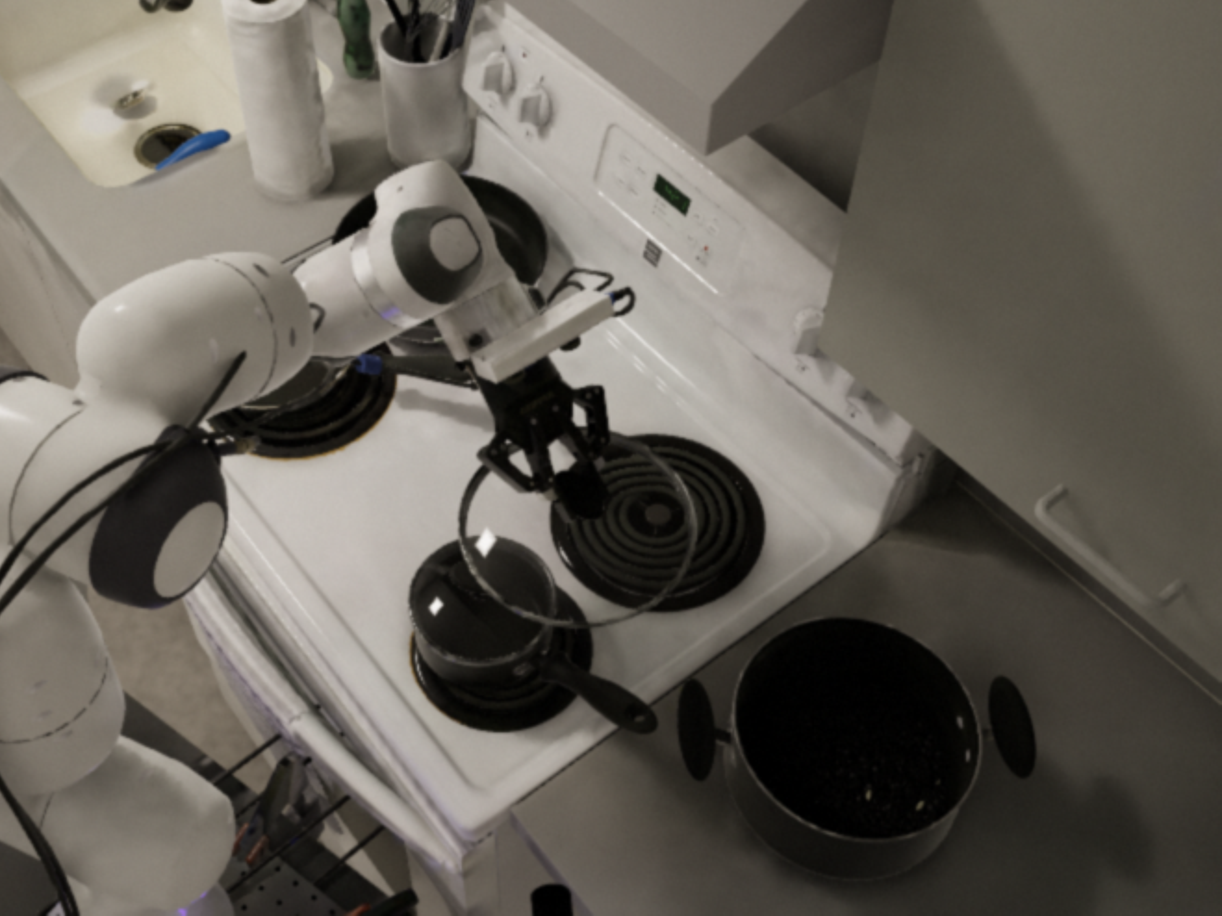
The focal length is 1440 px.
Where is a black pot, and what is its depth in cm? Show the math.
Pixel: (839, 853)
Edge pixels: (777, 634), (941, 841)
Apparent span = √((941 − 777)² + (841 − 634)²) = 264 px
Actual span ≈ 23.4 cm
Distance = focal length × actual span ÷ apparent span = 1440 × 23.4 ÷ 264 = 127.6 cm
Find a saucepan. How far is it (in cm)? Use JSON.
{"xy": [609, 701], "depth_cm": 133.4}
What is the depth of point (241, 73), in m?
1.78
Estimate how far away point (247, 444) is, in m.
0.99
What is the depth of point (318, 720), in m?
1.52
